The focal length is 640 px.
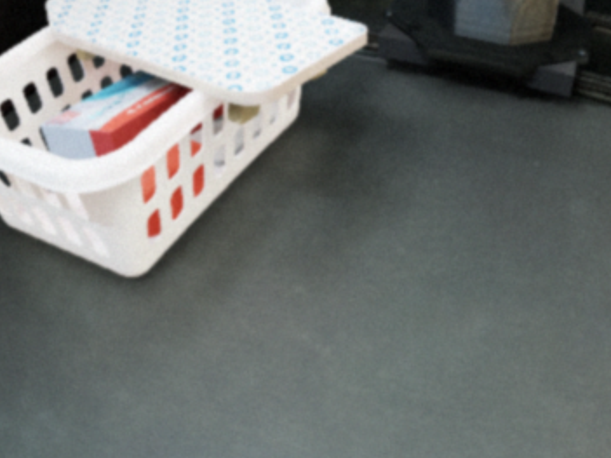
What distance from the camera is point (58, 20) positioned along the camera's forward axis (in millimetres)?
457

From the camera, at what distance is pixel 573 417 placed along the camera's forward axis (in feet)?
1.06

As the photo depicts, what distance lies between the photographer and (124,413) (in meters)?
0.34

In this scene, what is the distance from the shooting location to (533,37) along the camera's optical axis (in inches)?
22.32

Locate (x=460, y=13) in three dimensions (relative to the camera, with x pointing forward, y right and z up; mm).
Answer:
(562, 140, 201)

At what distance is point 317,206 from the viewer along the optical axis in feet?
1.52

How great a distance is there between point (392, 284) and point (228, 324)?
10.6 centimetres

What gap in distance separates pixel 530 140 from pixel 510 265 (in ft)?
0.51

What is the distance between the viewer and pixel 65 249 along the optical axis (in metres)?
0.43

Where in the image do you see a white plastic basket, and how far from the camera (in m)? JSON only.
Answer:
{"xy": [87, 188], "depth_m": 0.325}

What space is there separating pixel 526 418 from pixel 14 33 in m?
0.60

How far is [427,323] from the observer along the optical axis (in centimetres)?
37.9

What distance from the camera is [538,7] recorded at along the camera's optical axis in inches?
21.49

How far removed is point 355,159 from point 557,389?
24.3 cm

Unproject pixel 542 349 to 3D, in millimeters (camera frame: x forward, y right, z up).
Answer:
(360, 141, -69)

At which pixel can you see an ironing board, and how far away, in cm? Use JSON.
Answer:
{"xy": [96, 16], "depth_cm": 45.2}
